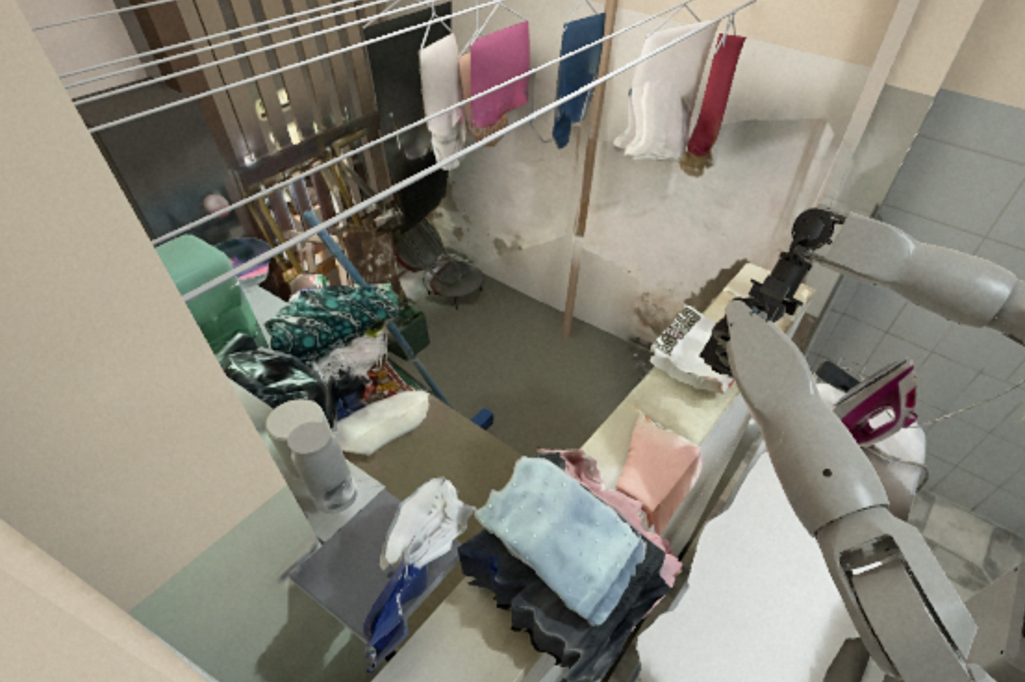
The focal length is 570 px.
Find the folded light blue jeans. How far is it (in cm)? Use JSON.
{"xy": [531, 527], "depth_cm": 67.8}
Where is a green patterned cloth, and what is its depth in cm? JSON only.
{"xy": [314, 334], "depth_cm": 149.8}
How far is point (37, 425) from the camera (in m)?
0.425
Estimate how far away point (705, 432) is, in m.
1.017
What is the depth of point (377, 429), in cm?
150.2
